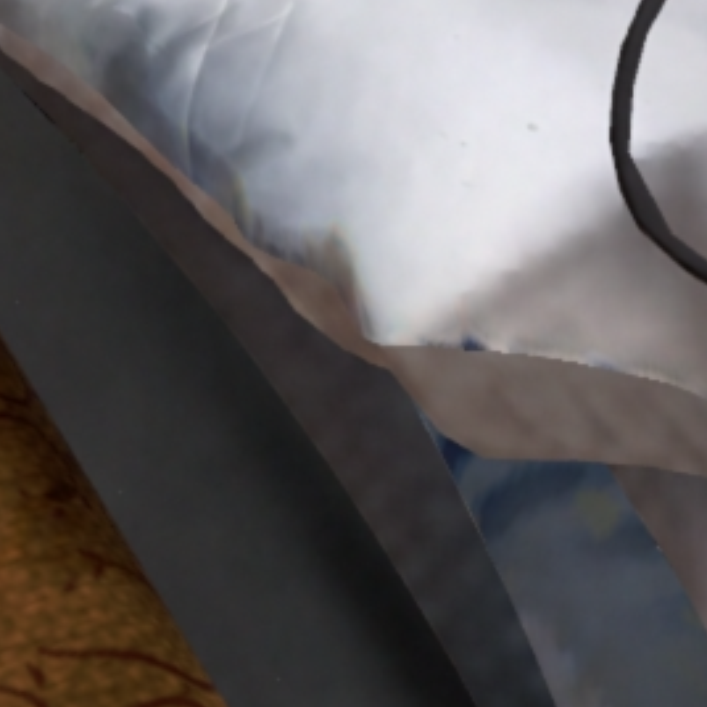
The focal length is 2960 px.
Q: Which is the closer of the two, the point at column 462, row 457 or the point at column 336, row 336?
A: the point at column 336, row 336
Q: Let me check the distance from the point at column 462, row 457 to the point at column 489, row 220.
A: ~32.0 cm
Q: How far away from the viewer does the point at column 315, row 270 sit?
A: ~94.1 cm
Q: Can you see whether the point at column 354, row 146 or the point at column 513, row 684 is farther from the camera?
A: the point at column 513, row 684
